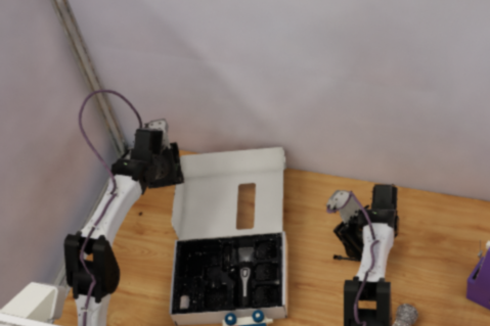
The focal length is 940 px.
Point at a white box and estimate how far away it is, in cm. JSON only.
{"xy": [243, 196], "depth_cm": 241.2}
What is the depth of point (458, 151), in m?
2.271
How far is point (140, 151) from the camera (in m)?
2.116
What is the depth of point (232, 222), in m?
2.359
